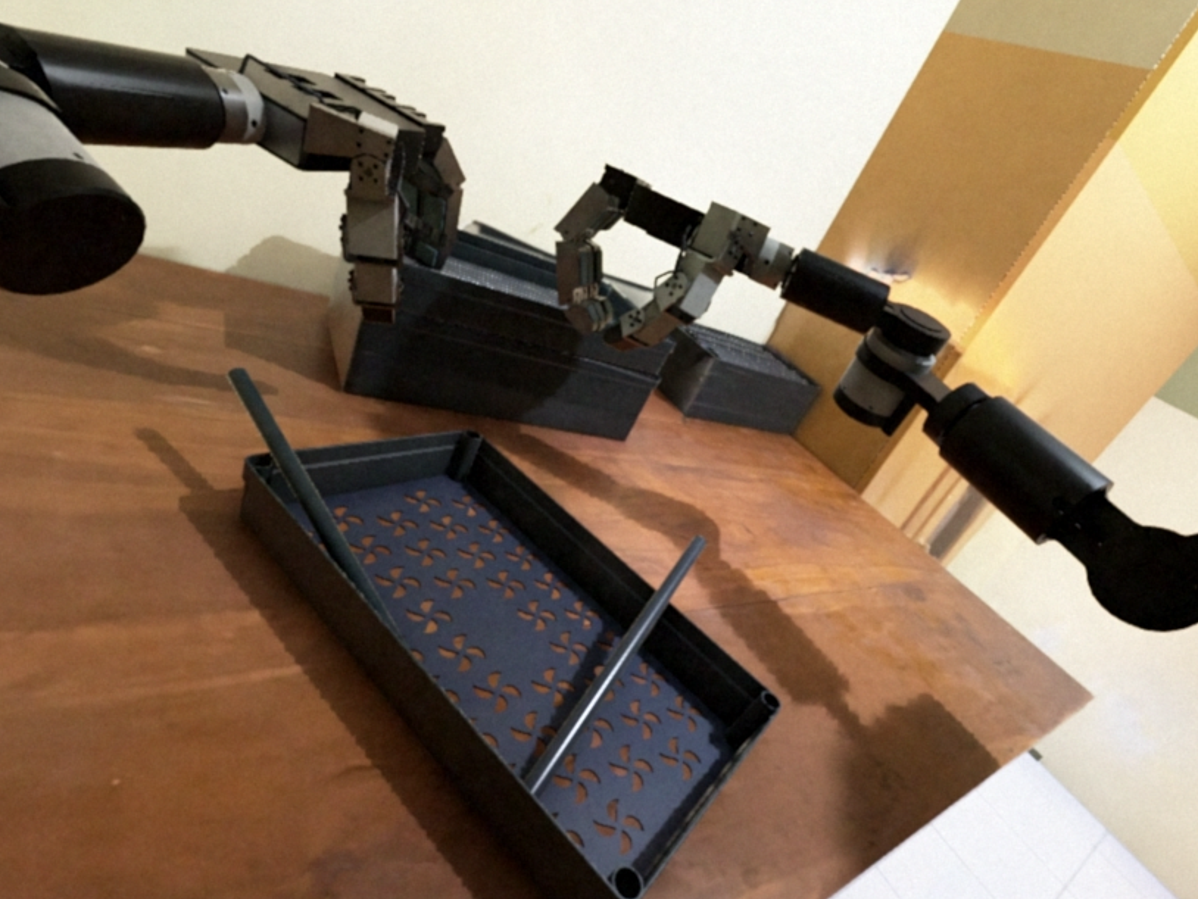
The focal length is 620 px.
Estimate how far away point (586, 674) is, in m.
0.437
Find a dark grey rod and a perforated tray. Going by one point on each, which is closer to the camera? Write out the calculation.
Dark grey rod: at (568, 739), depth ≈ 35.8 cm
Perforated tray: at (492, 626), depth ≈ 43.5 cm
Comparison: 35.8 < 43.5
Closer to the camera: dark grey rod
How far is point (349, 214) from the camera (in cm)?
43.3
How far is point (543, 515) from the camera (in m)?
0.528
